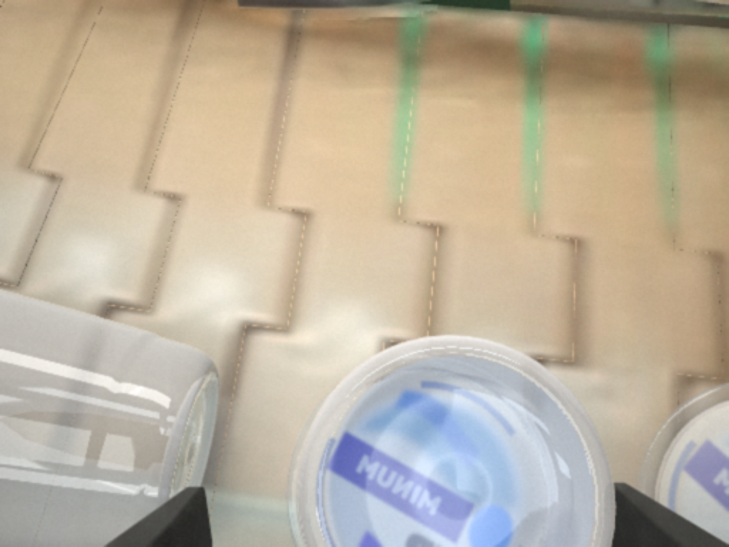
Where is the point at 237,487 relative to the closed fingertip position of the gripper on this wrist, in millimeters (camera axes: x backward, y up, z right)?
(-52, -13, -39)

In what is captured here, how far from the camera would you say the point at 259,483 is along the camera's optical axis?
0.540 ft

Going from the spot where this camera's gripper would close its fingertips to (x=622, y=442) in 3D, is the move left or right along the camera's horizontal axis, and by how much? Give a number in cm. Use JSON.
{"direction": "right", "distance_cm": 5.8}

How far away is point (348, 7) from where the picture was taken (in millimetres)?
202

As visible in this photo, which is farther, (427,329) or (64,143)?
(64,143)

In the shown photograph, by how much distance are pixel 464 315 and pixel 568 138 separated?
0.063 m

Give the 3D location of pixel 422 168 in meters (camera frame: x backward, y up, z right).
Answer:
(-0.191, 0.030, 0.017)

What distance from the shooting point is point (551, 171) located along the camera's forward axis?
0.623 ft

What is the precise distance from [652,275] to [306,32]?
0.127 metres

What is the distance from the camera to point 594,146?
192 millimetres

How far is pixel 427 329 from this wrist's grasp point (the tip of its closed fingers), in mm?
70

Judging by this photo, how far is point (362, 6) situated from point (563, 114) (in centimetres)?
6.9

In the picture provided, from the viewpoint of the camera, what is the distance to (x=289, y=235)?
186 millimetres

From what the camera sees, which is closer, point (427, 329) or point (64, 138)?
point (427, 329)

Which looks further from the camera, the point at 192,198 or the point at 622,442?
the point at 192,198

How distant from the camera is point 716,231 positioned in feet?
0.600

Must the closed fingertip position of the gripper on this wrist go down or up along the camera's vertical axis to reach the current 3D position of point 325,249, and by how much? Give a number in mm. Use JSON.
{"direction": "up", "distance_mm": 48}

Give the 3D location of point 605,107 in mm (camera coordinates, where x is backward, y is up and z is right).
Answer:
(-196, 50, 72)

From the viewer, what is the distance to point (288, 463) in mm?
166

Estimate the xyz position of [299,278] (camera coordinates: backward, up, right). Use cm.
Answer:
(-18.2, -0.1, -1.8)

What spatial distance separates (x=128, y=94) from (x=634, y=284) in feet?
0.521

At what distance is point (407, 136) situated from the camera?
0.195 meters

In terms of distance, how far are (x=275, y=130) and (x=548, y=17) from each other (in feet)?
0.306

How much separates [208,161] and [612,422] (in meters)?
0.133

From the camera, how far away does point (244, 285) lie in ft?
0.596
